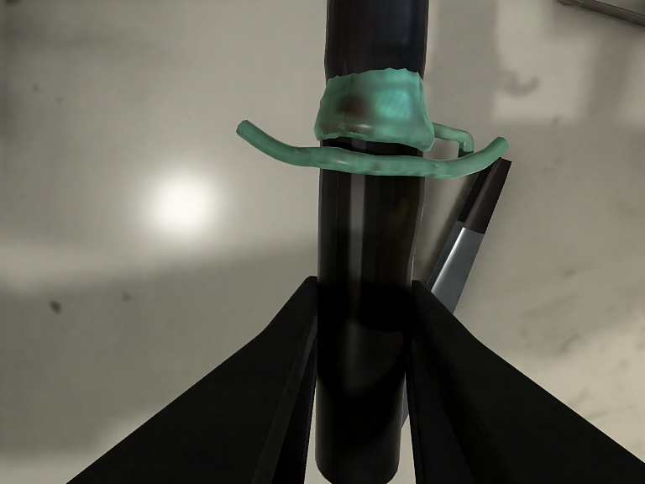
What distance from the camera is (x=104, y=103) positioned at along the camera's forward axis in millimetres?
194

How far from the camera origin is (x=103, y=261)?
0.699ft

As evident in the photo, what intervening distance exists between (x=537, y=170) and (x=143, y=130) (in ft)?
0.55

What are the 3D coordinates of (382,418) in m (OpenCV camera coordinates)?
(0.014, 0.042, 0.108)

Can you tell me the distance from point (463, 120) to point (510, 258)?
0.06 meters

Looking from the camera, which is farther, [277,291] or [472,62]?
[277,291]

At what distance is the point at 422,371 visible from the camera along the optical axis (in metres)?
0.10

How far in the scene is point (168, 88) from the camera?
0.19 metres

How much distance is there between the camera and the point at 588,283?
7.98 inches

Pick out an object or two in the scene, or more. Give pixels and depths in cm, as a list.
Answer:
- black tube (353, 373): 10.4 cm
- long thin metal rod (610, 9): 17.0 cm

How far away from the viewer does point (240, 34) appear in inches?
7.22

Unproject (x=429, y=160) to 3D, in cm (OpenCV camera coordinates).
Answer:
(2.2, -1.7, 9.4)

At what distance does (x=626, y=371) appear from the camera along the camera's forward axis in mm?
213

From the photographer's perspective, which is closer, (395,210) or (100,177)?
(395,210)

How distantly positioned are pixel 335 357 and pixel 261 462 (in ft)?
0.18

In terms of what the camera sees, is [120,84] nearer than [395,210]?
No

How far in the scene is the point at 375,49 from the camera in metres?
0.09

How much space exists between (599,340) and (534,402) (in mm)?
178
